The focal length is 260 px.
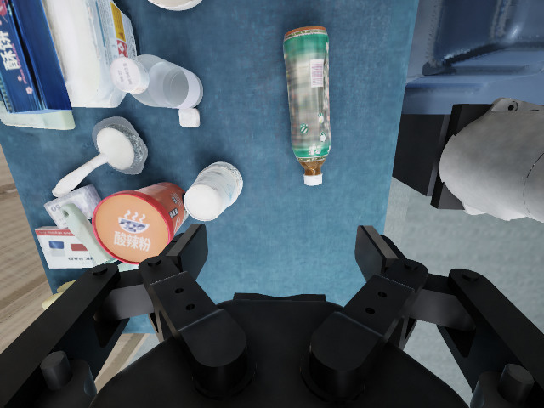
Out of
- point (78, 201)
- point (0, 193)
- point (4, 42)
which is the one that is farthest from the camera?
point (0, 193)

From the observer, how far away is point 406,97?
28.05 inches

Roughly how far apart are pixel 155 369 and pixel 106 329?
0.050 m

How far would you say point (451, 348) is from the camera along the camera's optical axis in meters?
0.091

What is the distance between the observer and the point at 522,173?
0.970 ft

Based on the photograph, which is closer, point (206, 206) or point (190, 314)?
point (190, 314)

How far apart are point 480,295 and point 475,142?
385mm

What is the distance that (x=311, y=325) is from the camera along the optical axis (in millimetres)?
73

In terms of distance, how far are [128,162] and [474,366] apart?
477 millimetres

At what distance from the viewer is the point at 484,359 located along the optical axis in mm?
74

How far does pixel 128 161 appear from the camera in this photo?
1.402 ft

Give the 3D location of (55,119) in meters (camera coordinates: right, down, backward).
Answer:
(-0.349, -0.136, -0.415)

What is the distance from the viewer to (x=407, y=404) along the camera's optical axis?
0.176ft

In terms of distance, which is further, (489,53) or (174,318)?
(489,53)

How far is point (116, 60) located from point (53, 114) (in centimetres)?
25.3

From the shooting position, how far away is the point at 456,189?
415 mm

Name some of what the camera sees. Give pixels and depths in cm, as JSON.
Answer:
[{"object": "clear bottle", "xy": [183, 90], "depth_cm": 33.7}, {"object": "white utensil", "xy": [120, 149], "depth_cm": 42.0}, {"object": "tea bottle", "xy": [306, 110], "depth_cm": 36.8}, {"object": "small white block", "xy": [191, 115], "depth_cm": 40.8}]

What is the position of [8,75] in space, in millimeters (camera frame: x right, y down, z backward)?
(-286, -140, -279)
